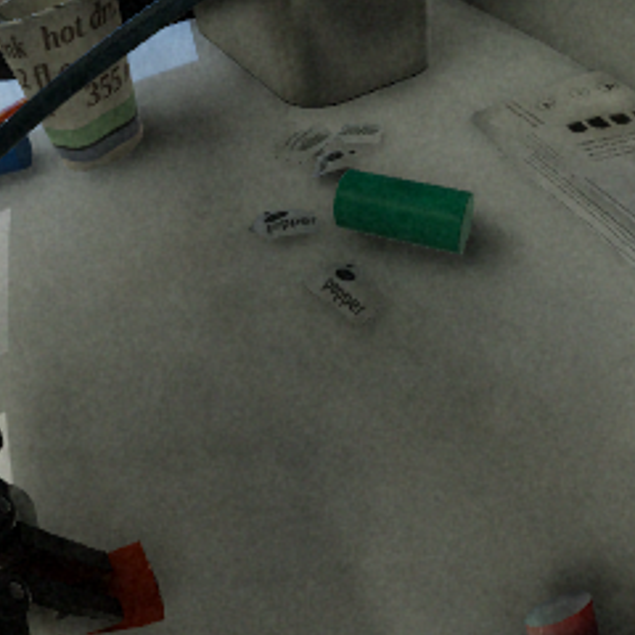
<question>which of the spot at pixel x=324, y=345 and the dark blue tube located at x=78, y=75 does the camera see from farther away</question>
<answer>Given the spot at pixel x=324, y=345 and the dark blue tube located at x=78, y=75, the farther one from the lens is the spot at pixel x=324, y=345.</answer>
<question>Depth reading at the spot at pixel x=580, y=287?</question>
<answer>The photo places the spot at pixel x=580, y=287 at a depth of 23.2 centimeters.</answer>
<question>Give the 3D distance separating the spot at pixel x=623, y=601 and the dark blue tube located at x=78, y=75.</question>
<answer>A string stretched from the spot at pixel x=623, y=601 to the dark blue tube located at x=78, y=75 would measure 23.9 centimeters.</answer>
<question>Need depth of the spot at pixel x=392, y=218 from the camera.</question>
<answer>The spot at pixel x=392, y=218 is at a depth of 24.5 centimeters.</answer>
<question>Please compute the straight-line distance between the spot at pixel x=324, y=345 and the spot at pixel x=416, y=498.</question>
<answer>From the spot at pixel x=324, y=345 to the spot at pixel x=416, y=498 it is 7.6 centimeters.</answer>
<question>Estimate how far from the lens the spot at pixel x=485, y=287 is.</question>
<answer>The distance from the camera to the spot at pixel x=485, y=287 comes out to 24.0 centimeters.</answer>
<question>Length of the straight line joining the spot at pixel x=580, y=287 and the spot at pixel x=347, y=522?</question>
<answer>The straight-line distance between the spot at pixel x=580, y=287 and the spot at pixel x=347, y=522 is 14.2 centimeters.</answer>
